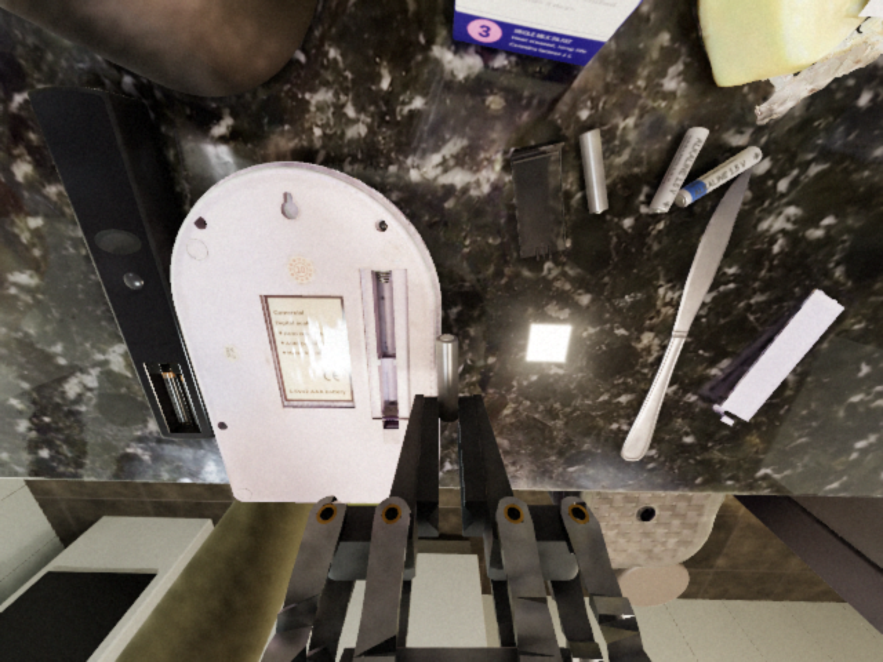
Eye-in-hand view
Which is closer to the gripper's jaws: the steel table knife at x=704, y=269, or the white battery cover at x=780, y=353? steel table knife
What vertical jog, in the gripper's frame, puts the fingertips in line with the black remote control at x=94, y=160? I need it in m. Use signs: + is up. 0.115
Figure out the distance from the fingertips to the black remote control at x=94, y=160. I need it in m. 0.232
